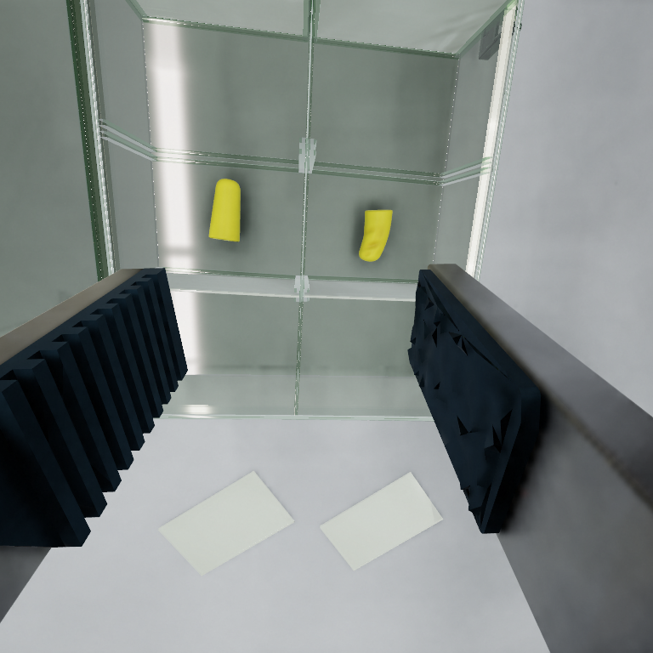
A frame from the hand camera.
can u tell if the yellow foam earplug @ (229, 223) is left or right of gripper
Left.

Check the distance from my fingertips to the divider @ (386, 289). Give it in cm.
8.1 centimeters.

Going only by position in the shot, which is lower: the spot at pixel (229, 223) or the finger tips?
The finger tips.

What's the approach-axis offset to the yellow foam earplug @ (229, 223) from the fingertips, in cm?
8.1 centimeters.

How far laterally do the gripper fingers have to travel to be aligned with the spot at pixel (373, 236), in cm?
2.9 centimeters right.

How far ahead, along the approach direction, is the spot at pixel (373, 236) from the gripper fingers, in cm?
8.5 centimeters.

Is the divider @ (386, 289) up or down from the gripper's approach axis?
Down.

